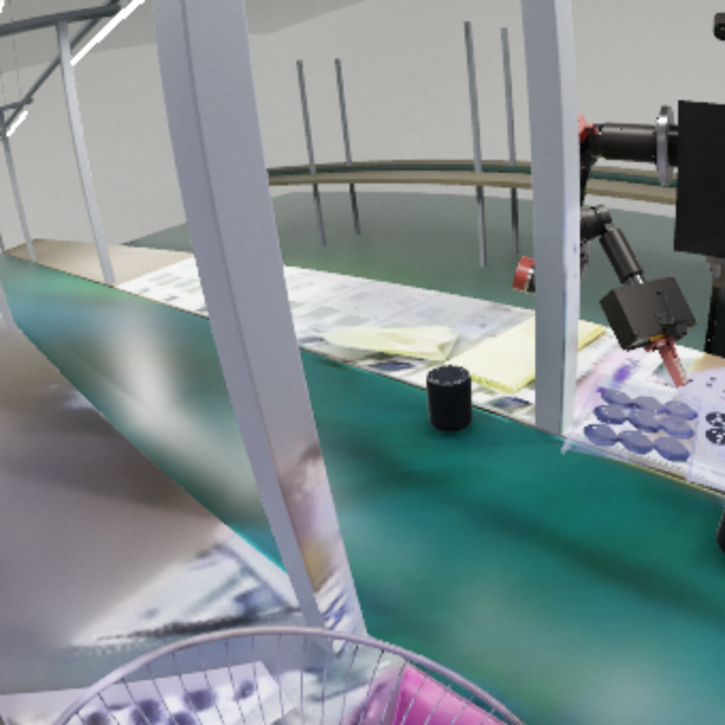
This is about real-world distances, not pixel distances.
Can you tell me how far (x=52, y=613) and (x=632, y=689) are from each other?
0.677 meters

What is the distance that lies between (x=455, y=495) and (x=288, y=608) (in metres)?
0.268

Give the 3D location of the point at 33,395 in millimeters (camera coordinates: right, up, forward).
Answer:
(-840, -65, 1233)

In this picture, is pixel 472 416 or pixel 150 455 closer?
pixel 472 416

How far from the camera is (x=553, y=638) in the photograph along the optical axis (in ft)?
1.556

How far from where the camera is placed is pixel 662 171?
35.52 inches

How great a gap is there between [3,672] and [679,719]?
73.7 cm

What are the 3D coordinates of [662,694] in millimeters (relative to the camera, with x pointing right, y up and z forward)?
(270, -302, 385)

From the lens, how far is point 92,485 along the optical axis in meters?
0.835

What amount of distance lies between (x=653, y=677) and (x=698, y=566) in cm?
16.6

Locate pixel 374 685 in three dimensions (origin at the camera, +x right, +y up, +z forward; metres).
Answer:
(0.005, -0.302, 0.456)

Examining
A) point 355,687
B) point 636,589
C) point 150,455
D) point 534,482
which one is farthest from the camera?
point 150,455

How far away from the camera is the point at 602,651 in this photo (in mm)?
446

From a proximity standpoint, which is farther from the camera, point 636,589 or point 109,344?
point 109,344

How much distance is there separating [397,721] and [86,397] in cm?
105.2

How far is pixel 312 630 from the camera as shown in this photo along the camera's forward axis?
369 mm

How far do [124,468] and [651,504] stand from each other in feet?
2.676

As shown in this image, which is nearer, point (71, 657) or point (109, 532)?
point (71, 657)

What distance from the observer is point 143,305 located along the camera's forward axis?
1784 millimetres

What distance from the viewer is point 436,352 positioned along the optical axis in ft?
3.512

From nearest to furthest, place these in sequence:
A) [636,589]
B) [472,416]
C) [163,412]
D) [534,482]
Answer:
[636,589]
[534,482]
[472,416]
[163,412]

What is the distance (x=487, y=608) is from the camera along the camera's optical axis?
0.526m

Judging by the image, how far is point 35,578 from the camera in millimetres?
640
